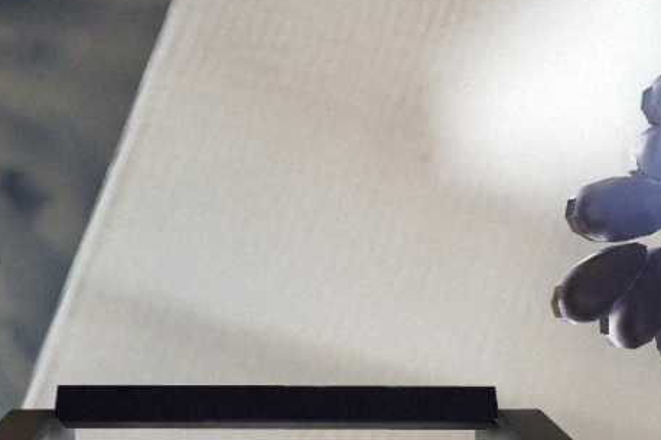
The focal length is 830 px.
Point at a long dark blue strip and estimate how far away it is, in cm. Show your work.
Location: (386, 408)
Opposite edges: (55, 407), (497, 407)
Size in the image = 497 - 55 = 442 px
Physical size ~ 5.2 cm
Depth = focal length * physical size / size in the image = 830 * 5.2 / 442 = 9.8 cm
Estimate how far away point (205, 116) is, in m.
0.134
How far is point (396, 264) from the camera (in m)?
0.132
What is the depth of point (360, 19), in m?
0.136
